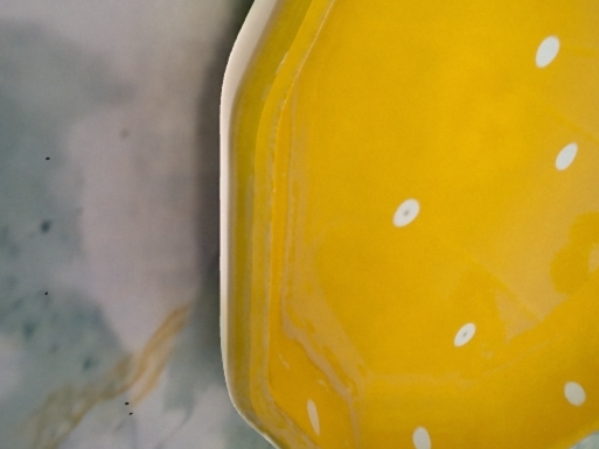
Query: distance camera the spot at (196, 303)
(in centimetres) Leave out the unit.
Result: 16.5
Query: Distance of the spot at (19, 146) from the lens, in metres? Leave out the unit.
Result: 0.127
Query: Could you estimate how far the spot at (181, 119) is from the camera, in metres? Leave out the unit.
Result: 0.142
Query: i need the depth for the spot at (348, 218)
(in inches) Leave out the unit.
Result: 6.4
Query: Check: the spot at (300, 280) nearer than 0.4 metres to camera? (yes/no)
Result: yes
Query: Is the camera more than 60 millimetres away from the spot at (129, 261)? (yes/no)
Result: yes
